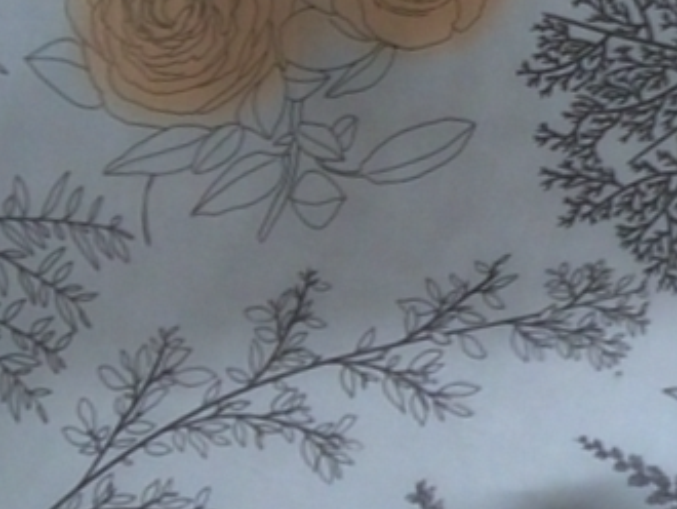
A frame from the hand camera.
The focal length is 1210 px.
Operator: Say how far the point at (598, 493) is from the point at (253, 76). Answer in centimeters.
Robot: The distance is about 9.2 centimeters.
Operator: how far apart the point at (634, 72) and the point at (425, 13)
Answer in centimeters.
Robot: Around 3.7 centimeters.
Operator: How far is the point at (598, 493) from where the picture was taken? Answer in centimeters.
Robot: I'd say 19.8 centimeters.
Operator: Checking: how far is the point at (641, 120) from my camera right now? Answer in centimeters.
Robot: 19.7 centimeters.
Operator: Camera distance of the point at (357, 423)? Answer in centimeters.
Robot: I'd say 20.5 centimeters.
